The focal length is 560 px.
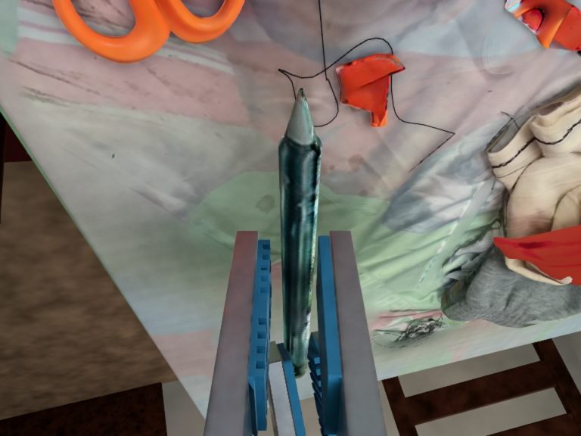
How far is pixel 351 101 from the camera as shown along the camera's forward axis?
25.5 centimetres

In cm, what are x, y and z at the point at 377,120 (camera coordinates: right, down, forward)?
(4.2, -4.7, 26.8)

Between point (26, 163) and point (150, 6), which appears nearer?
point (150, 6)

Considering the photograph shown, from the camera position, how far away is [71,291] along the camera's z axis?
1.877 m

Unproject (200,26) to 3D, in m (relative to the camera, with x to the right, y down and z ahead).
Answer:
(-0.033, -0.070, 0.204)

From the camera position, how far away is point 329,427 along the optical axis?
0.124 m

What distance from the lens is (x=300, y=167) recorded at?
11.0 centimetres

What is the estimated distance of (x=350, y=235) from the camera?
14.8 cm

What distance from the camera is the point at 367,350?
0.387 ft

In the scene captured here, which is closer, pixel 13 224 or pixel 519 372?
pixel 519 372

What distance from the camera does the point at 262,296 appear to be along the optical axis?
0.133 m

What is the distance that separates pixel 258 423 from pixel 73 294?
6.314 feet

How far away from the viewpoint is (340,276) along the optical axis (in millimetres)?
136

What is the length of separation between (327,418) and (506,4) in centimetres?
19.4

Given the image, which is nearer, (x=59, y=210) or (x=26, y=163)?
(x=26, y=163)

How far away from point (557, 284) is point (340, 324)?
1.068 feet

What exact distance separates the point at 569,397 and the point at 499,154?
3.602 feet
